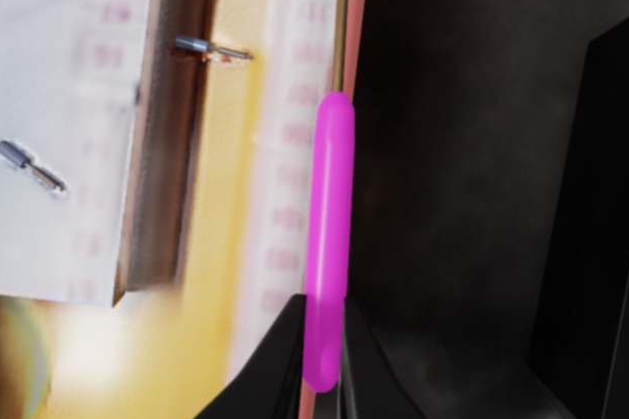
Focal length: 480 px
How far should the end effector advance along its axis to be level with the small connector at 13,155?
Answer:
1.0 centimetres
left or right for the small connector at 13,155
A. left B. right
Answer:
A.
